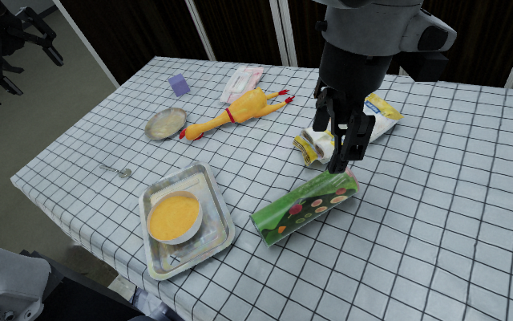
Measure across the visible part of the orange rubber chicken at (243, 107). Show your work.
Real span ≈ 33.4 cm
Opposite edges: (179, 135), (288, 89)
Span in pixels = sqrt((288 - 179)^2 + (135 - 89)^2) = 118 px
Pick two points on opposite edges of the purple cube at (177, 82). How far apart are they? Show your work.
Real span ≈ 6.4 cm
Opposite edges: (174, 76), (183, 93)
Span in pixels = sqrt((183 - 174)^2 + (93 - 76)^2) = 19 px
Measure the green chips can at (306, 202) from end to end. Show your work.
Real span ≈ 19.8 cm
Opposite edges: (258, 231), (352, 176)
Span in pixels = sqrt((352 - 258)^2 + (231 - 176)^2) = 109 px
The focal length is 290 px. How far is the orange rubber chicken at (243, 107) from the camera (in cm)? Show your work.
Depth = focal length * real span / span in pixels = 290 * 33.4 / 118 = 82.1 cm
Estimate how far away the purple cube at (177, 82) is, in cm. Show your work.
Depth = focal length * real span / span in pixels = 290 * 6.4 / 19 = 97.7 cm
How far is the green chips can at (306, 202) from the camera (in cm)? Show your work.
Depth = focal length * real span / span in pixels = 290 * 19.8 / 109 = 52.7 cm
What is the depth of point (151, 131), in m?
0.873
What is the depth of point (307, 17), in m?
1.059
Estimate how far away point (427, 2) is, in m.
1.045
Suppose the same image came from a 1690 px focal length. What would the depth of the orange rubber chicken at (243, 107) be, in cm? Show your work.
Depth = focal length * real span / span in pixels = 1690 * 33.4 / 118 = 478.4 cm
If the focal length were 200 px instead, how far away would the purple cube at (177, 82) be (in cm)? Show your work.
Depth = focal length * real span / span in pixels = 200 * 6.4 / 19 = 67.4 cm
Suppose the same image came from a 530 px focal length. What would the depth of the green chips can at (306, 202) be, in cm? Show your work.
Depth = focal length * real span / span in pixels = 530 * 19.8 / 109 = 96.3 cm
